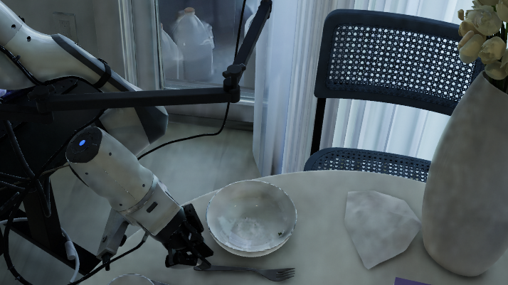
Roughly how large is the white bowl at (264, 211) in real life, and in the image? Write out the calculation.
Real span ≈ 17.8 cm
Edge pixels: (205, 218), (296, 218)
Span in pixels = 296 - 205 = 91 px
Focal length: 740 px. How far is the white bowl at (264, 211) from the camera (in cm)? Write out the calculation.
Distance = focal length * real span / span in pixels = 740 * 17.8 / 91 = 144.7 cm
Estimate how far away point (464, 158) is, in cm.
126.8
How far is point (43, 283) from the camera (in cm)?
222.7
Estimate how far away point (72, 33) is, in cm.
242.9
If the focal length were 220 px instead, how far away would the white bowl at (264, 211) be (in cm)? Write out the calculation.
Distance = focal length * real span / span in pixels = 220 * 17.8 / 91 = 43.0 cm
